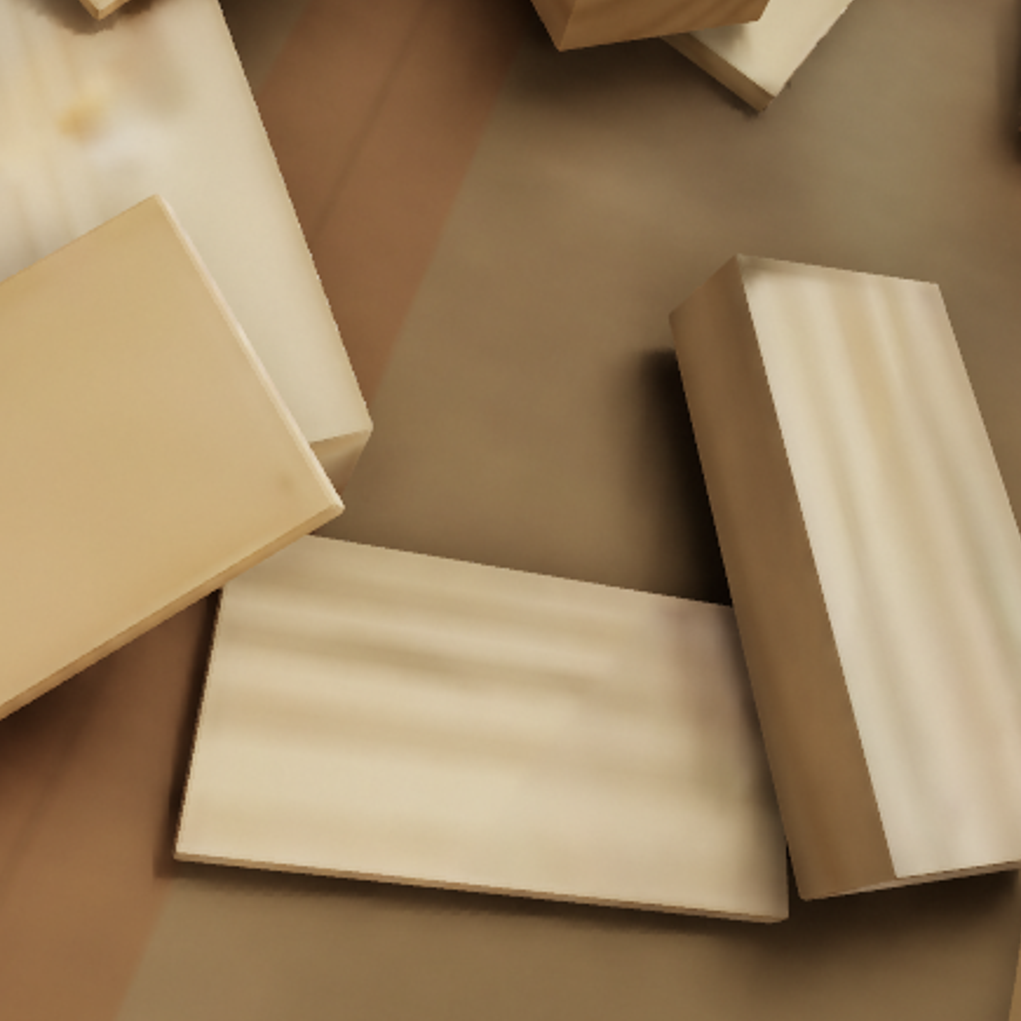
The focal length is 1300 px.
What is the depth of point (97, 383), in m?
0.158
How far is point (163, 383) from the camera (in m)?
0.158
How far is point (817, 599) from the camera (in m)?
0.189
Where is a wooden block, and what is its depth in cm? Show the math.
Position in the image: (850, 648)
Edges: (823, 267), (962, 877)
Size in pixels = √((962 − 823)² + (877 − 267)²) = 626 px
Actual size ≈ 9.7 cm
Distance = focal length × actual size / size in pixels = 1300 × 9.7 / 626 = 20.1 cm
